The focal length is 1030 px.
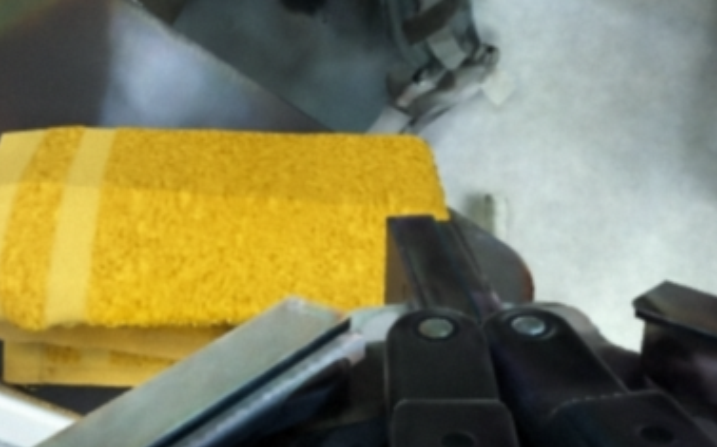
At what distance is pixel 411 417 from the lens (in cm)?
10.2

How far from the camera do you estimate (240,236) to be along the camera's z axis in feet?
1.157

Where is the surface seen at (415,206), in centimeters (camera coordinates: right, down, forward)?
(2.0, -0.6, 37.0)

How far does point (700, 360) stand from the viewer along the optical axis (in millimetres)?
120

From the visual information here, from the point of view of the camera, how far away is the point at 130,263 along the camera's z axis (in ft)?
1.118

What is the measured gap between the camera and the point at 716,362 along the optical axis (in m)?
0.120

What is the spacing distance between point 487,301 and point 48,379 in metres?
0.288

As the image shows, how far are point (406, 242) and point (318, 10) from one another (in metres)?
0.690

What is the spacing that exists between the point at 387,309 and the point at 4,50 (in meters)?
0.326

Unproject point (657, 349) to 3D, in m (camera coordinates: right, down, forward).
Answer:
(0.034, 0.014, 0.123)

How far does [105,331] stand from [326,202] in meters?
0.096

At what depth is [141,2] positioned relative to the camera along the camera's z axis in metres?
1.140

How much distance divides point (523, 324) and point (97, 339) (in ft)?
0.913

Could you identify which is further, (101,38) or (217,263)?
(101,38)

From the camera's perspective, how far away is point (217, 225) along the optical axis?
1.158 ft

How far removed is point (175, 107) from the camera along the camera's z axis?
1.382 ft

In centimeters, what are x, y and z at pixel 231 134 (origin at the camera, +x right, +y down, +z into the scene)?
(-4.9, -3.4, 39.3)

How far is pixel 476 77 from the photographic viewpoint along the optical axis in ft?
3.632

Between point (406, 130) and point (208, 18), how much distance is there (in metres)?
0.269
